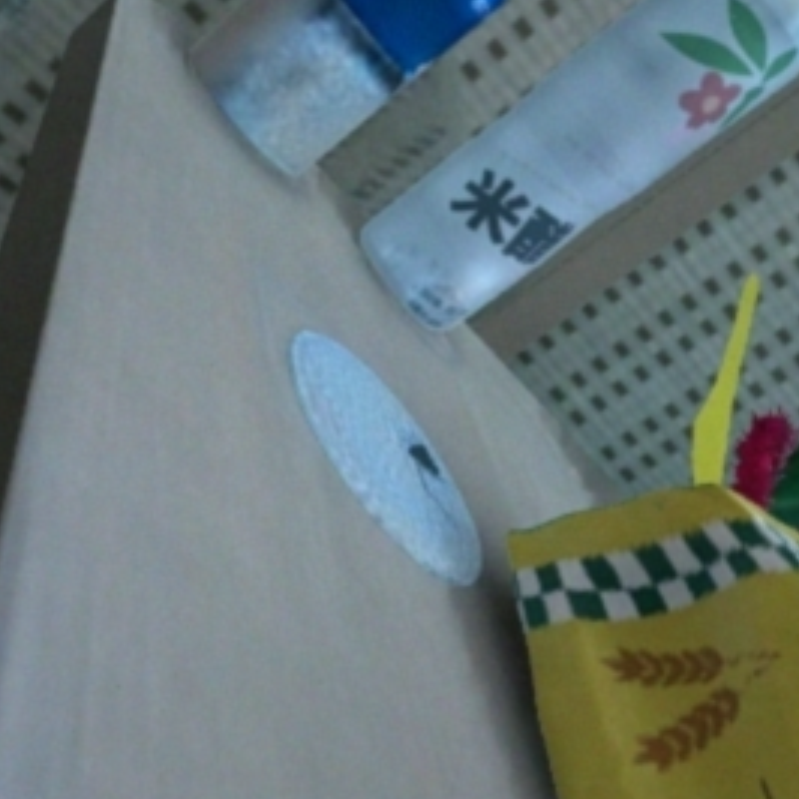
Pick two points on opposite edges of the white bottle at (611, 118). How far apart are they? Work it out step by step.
Physical span ≈ 5.5 cm
Edges: (565, 60), (658, 176)
Span in pixels = √((658 − 565)² + (176 − 60)²) = 149 px
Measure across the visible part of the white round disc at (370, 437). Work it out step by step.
Physical span ≈ 7.2 cm
Edges: (301, 334), (468, 585)
Span in pixels = √((468 − 301)² + (585 − 334)²) = 301 px
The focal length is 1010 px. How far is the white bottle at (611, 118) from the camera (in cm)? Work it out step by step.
Distance = focal length × physical span ÷ span in pixels = 1010 × 5.5 ÷ 149 = 37.3 cm
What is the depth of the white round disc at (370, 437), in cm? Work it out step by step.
Distance = focal length × physical span ÷ span in pixels = 1010 × 7.2 ÷ 301 = 24.2 cm
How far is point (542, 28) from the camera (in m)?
0.535
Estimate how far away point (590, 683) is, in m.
0.210
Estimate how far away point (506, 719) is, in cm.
20.7
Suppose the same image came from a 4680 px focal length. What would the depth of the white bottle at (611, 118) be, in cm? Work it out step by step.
Distance = focal length × physical span ÷ span in pixels = 4680 × 5.5 ÷ 149 = 172.8 cm
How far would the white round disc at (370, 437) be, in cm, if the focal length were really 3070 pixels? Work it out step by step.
Distance = focal length × physical span ÷ span in pixels = 3070 × 7.2 ÷ 301 = 73.4 cm
